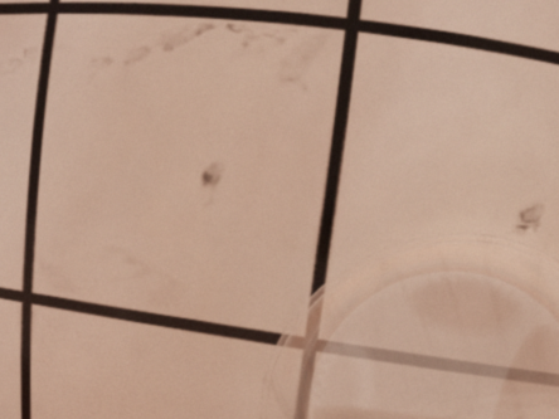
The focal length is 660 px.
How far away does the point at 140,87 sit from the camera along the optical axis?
206 millimetres

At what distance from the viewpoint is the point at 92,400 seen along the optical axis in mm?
216

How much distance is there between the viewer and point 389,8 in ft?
0.634

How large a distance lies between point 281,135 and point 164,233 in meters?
0.048

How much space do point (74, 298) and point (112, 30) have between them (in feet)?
0.295

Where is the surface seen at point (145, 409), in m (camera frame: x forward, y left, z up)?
(0.213, 0.046, -0.067)

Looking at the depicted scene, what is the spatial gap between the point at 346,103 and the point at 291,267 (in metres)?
0.053

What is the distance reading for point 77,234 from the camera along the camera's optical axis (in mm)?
212

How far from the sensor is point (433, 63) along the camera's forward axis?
0.632 ft

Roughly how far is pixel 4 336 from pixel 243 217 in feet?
0.323

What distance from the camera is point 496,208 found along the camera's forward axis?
0.193 metres

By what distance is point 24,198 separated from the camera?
0.214 m

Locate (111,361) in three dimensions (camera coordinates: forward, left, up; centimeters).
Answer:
(21.4, 5.7, -5.1)

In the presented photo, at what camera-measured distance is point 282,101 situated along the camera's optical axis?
200mm

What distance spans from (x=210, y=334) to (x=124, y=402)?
4.1cm

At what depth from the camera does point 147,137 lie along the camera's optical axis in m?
0.207

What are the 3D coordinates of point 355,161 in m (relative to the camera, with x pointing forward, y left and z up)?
(0.198, -0.023, 0.015)
